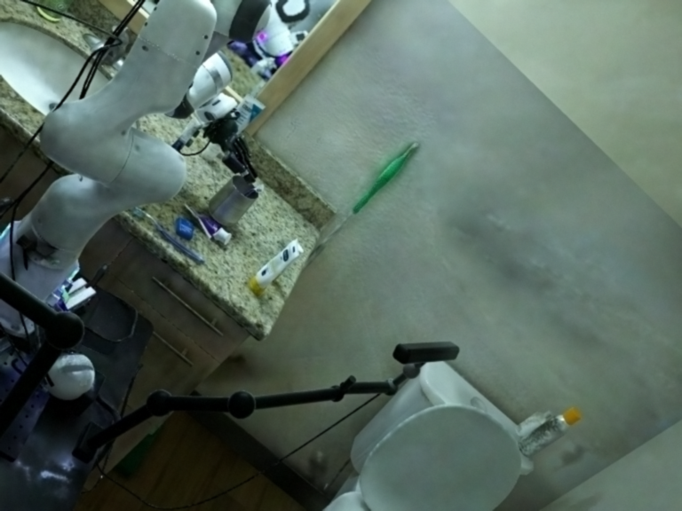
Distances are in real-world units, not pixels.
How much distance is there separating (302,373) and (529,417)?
27.72 inches

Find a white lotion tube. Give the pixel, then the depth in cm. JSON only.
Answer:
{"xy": [288, 255], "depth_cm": 192.5}

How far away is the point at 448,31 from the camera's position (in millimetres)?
2086

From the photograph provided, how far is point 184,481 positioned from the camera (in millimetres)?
2609

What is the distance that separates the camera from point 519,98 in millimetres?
2126

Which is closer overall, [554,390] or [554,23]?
[554,23]

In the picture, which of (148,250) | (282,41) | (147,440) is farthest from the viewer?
(147,440)

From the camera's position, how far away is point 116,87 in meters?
1.361

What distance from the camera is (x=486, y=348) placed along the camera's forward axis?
2.468 metres

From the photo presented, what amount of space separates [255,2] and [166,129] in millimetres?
828

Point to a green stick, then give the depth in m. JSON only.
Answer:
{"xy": [379, 182], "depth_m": 2.255}

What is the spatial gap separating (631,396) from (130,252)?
148.2 cm

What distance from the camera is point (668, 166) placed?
212.7 centimetres

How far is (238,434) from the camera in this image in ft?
9.175

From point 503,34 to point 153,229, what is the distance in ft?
3.171

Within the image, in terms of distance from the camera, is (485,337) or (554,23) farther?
(485,337)

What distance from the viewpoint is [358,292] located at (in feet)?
8.101

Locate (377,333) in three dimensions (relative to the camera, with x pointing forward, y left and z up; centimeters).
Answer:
(251.9, -11.0, -23.2)

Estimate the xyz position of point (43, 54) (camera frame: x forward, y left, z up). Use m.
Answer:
(2.180, 0.769, 0.521)
